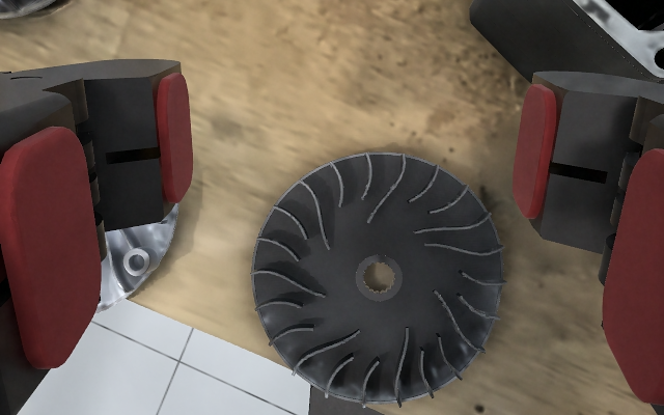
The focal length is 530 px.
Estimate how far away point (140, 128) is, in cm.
13.0
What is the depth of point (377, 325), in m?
0.261
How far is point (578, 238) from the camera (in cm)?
13.0
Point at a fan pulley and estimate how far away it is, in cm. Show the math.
Position in the image: (349, 327)
Opposite edges: (352, 401), (403, 153)
Size in pixels = sqrt((403 - 352)^2 + (401 - 153)^2) = 253 px
Real size: about 12.3 cm
Depth = focal length * real size / size in pixels = 530 * 12.3 / 253 = 25.8 cm
